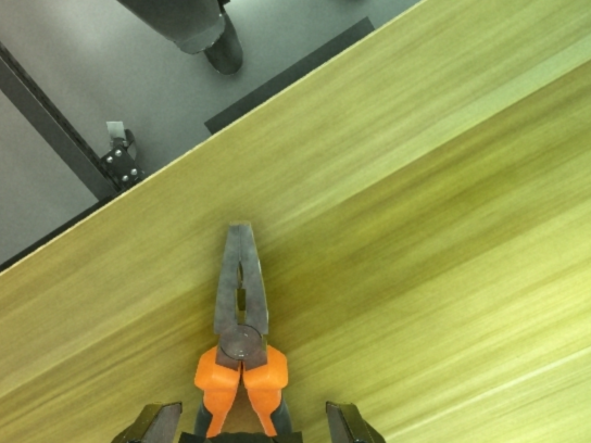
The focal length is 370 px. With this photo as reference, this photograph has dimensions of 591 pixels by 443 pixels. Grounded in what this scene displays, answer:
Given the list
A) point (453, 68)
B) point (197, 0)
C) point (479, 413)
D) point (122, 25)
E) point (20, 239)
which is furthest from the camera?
point (20, 239)

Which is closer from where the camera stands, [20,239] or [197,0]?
[197,0]

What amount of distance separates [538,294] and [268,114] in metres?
0.155

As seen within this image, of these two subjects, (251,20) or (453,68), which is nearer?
(453,68)

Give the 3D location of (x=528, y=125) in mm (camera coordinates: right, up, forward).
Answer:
(96, 40, 158)

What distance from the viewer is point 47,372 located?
0.183 m

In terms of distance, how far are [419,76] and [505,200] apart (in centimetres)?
6.8

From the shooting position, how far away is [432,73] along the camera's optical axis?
0.486 feet

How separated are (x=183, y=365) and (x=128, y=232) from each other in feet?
0.249

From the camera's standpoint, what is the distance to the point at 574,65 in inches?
5.97

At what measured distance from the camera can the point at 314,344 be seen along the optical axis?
0.188m

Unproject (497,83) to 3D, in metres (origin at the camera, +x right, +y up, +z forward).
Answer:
(0.080, 0.055, 0.151)

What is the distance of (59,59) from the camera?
2.310 ft

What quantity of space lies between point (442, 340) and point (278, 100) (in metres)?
0.143

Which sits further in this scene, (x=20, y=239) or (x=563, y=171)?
(x=20, y=239)

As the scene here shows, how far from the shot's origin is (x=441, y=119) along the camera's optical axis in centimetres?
15.5

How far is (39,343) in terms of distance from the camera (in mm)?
177

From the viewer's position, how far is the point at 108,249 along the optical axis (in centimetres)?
16.3

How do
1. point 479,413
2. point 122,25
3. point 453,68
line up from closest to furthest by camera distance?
1. point 453,68
2. point 479,413
3. point 122,25

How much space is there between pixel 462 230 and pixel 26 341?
21.8 centimetres

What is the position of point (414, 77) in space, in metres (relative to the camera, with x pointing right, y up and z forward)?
(0.047, 0.057, 0.148)

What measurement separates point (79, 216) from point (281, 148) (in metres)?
0.509

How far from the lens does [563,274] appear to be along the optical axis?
184 millimetres
